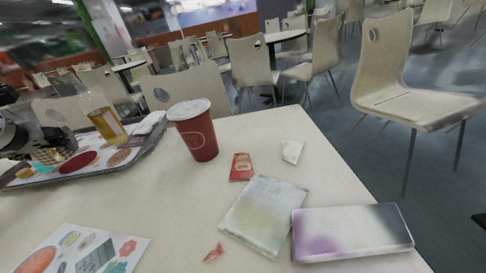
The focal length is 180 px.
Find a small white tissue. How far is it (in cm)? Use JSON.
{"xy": [293, 153], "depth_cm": 36.5}
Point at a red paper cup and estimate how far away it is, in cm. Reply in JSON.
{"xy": [202, 142], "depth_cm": 37.5}
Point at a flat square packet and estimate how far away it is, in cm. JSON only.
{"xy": [266, 202], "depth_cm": 28.1}
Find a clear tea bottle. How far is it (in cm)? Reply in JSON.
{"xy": [88, 101], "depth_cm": 45.3}
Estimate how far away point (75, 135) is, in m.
0.681
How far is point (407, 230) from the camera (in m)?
0.210
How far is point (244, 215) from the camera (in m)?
0.271
